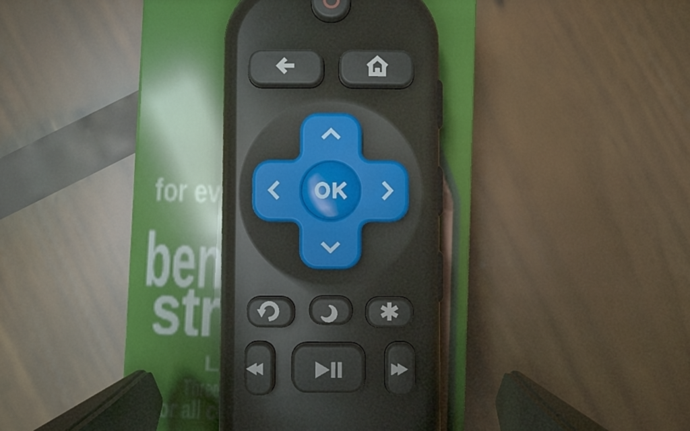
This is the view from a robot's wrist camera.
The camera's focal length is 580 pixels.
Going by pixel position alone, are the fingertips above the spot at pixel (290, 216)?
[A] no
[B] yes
A
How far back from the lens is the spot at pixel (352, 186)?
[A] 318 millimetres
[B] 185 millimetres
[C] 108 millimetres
C
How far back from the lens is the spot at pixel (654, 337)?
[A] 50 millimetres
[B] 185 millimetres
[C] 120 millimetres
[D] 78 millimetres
B
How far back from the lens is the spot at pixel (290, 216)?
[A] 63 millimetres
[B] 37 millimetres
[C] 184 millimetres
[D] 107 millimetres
D
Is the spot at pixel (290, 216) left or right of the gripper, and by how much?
Left: 7 millimetres.
